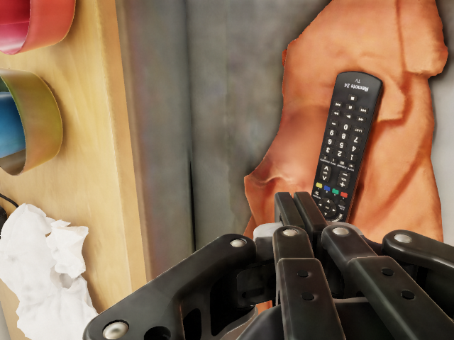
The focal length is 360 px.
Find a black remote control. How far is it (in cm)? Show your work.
Position in the image: (336, 171)
Opposite edges: (322, 140), (365, 151)
Size in pixels = sqrt((365 - 322)**2 + (151 - 140)**2) = 44 px
Real size ~ 5.0 cm
Distance = focal length * real size / size in pixels = 360 * 5.0 / 44 = 40.9 cm
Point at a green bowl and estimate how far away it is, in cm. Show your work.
Position in the image: (49, 129)
Opposite edges: (31, 72), (31, 169)
Size in pixels = 169 - 72 = 97 px
Real size ~ 10.4 cm
Distance = focal length * real size / size in pixels = 360 * 10.4 / 97 = 38.6 cm
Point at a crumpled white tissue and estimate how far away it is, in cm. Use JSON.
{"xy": [70, 242], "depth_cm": 41.6}
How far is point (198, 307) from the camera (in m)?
0.10
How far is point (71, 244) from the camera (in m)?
0.42
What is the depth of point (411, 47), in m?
0.35
